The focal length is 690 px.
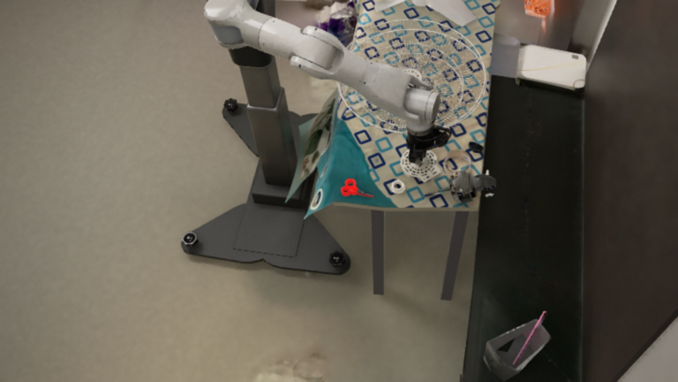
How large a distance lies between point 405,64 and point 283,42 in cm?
64.7

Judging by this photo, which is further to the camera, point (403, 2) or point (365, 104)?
point (403, 2)

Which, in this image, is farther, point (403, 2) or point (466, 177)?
point (403, 2)

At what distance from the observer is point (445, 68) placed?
7.586 feet

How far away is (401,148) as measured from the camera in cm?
214.7

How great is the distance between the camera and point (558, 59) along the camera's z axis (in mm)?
2413

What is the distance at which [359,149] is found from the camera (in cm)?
215.1

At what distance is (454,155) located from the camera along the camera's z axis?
83.08 inches

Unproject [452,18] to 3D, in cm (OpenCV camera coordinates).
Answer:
(39.3, -59.8, 240.9)

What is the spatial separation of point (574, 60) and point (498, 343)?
1.089m

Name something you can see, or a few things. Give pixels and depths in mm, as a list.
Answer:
- grey basket [504,360]: 1900 mm
- white rectangular box [553,66]: 2396 mm
- tape roll [458,153]: 2102 mm
- grey fan motor [466,187]: 1958 mm
- red scissors [352,188]: 2066 mm

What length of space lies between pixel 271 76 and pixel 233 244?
0.796m

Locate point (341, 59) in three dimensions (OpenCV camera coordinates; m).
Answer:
(0.006, -0.329, 1.747)

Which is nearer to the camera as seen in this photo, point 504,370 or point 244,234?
point 504,370

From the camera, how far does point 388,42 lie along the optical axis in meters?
2.357

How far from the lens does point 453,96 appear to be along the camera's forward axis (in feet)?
7.366

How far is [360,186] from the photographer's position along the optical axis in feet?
6.822

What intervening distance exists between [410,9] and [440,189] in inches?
30.08
